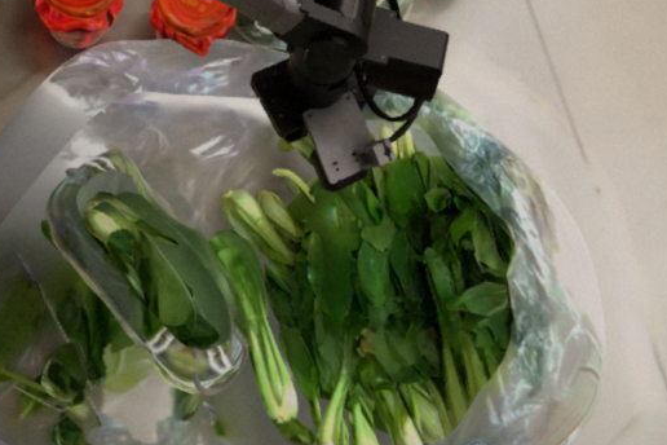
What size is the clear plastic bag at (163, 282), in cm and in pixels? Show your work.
Physical size ≈ 25.2 cm
Edges: (70, 168), (237, 374)
Size in the image = √((237 - 70)² + (374 - 168)²) = 265 px
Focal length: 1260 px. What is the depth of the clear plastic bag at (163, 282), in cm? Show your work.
Distance from the camera = focal length × physical size / size in the image = 1260 × 25.2 / 265 = 119.8 cm
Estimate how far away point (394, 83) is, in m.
1.077
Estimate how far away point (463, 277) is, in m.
1.329
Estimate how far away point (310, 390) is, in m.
1.325
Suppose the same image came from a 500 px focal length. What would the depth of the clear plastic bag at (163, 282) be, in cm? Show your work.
Distance from the camera = focal length × physical size / size in the image = 500 × 25.2 / 265 = 47.5 cm
